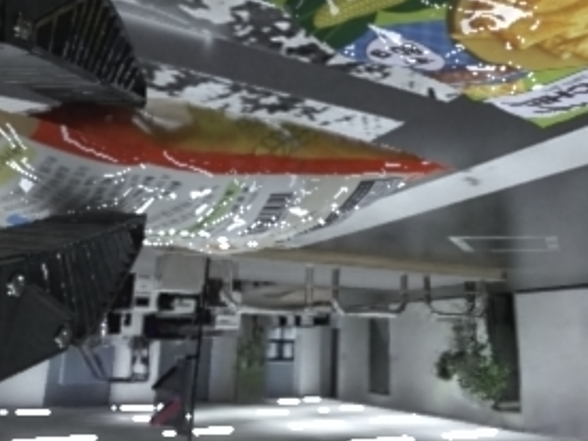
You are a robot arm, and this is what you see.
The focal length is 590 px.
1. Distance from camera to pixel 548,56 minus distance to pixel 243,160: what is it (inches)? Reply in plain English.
The depth of pixel 548,56 exceeds that of pixel 243,160 by 2.2 inches.
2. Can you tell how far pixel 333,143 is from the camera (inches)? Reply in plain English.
The distance from the camera to pixel 333,143 is 9.0 inches.
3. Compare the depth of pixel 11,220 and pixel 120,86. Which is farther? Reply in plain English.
When pixel 11,220 and pixel 120,86 are compared by camera distance, the farther is pixel 11,220.
